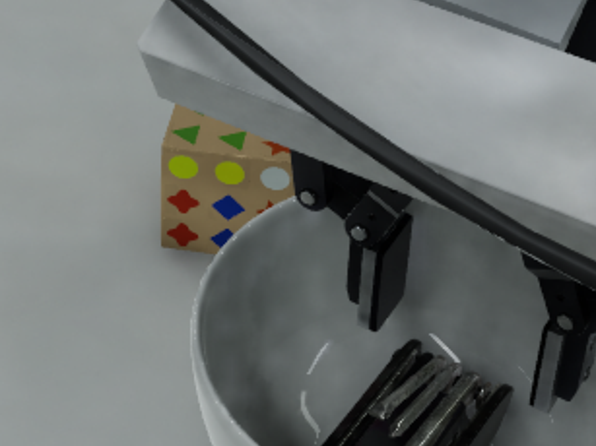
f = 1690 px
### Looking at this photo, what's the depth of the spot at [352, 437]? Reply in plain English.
Close to 57.8 cm.

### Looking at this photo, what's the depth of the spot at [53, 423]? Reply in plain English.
Close to 61.7 cm.

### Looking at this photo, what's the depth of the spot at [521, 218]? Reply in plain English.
Close to 36.9 cm.

